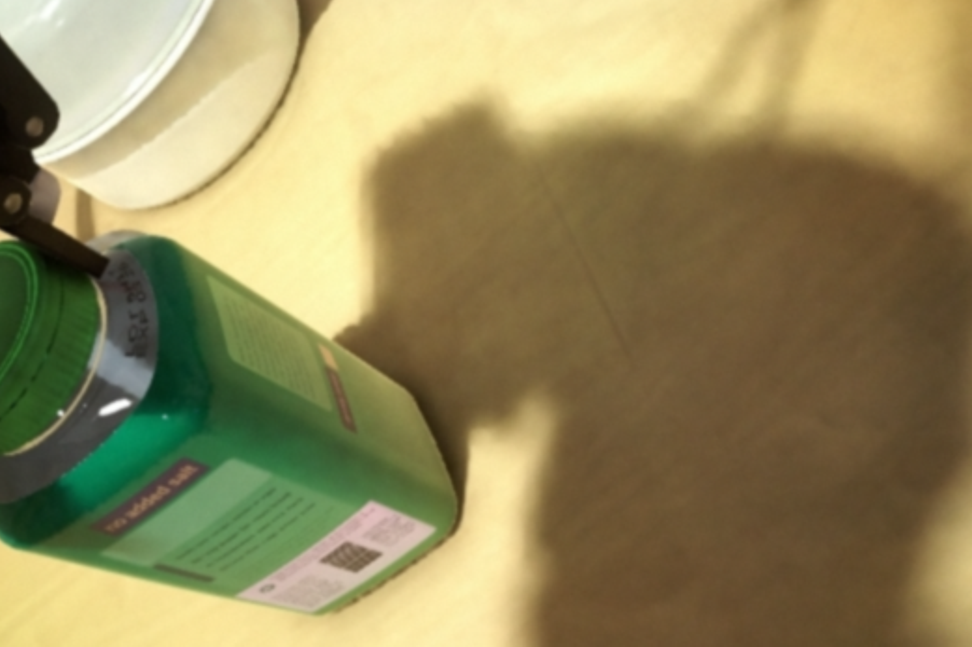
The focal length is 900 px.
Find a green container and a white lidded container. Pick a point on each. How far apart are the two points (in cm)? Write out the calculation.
Green container: at (239, 487), depth ≈ 27.5 cm
White lidded container: at (196, 96), depth ≈ 48.8 cm
Offset in the image plane ≈ 17.4 cm
Depth offset = 48.8 - 27.5 = 21.3 cm
Straight-line distance = √(offset in the image plane² + depth offset²) = √(17.4² + 21.3²) = 27.5 cm
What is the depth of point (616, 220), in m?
0.38
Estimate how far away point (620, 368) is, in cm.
35.4
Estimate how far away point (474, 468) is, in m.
0.37
